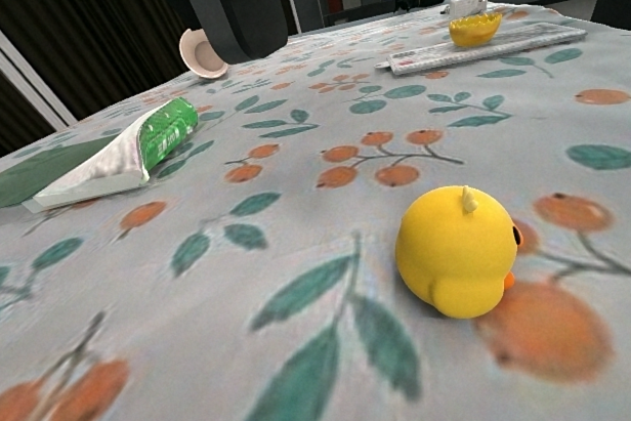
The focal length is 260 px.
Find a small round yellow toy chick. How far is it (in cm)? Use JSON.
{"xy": [455, 254], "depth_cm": 5.7}
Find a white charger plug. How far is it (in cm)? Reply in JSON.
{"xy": [473, 5], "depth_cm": 41.0}
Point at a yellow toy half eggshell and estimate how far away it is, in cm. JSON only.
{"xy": [464, 29], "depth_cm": 24.5}
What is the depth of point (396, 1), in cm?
69.3
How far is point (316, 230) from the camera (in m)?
0.11
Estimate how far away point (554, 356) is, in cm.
6.1
